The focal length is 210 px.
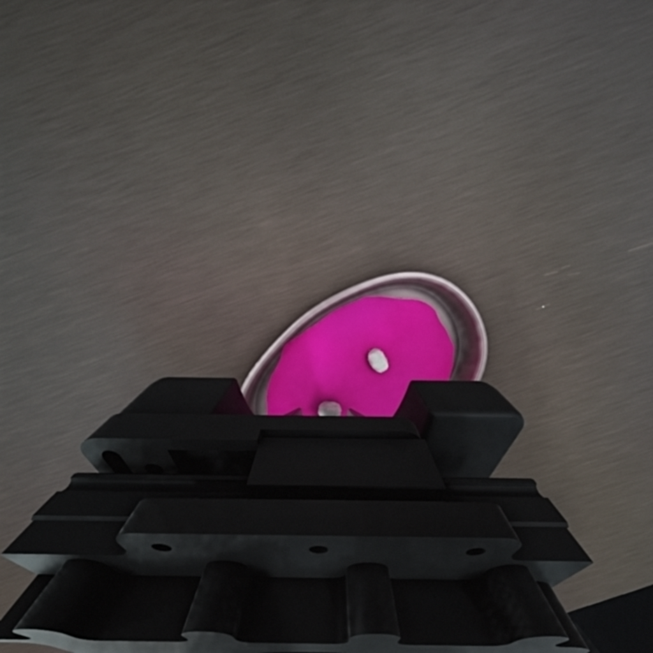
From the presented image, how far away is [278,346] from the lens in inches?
5.78

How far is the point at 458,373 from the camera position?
167mm

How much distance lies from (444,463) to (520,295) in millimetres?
184

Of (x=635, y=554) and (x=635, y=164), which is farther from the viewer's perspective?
(x=635, y=554)

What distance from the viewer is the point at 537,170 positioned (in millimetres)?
156

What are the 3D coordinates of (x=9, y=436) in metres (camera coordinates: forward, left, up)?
(0.171, 0.262, -0.091)

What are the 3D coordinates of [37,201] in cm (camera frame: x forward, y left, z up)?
(15.1, 21.1, 9.2)

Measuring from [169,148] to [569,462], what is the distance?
1.362 feet

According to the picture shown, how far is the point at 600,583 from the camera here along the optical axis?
7.87 inches

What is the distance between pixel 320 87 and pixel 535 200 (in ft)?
0.592

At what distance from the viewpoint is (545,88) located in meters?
0.150

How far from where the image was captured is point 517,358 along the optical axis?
0.172 metres

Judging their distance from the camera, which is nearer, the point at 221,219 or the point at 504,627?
the point at 504,627

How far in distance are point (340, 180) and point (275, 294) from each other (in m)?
0.098

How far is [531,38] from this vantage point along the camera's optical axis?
14.6 centimetres

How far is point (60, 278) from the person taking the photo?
15.8cm

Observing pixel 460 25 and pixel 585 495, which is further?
pixel 585 495
